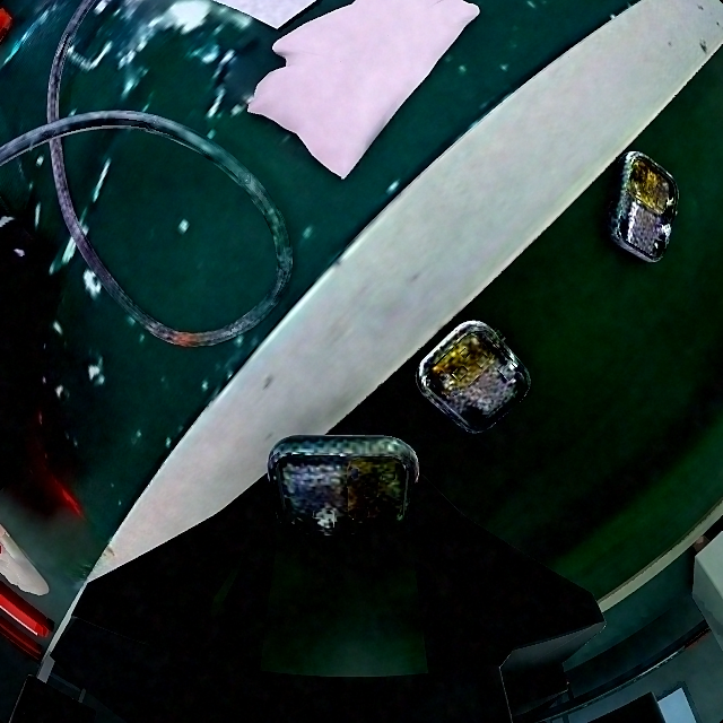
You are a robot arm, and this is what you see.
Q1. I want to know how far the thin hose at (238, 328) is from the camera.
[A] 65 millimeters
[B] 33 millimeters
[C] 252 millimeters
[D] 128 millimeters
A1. D

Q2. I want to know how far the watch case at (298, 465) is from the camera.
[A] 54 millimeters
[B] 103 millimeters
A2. B

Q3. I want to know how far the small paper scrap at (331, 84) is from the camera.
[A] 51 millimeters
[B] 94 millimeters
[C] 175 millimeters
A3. B

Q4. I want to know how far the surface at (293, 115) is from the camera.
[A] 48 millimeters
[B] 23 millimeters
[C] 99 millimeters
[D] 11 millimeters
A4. C

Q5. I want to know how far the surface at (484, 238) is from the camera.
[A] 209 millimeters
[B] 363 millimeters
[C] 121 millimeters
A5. C

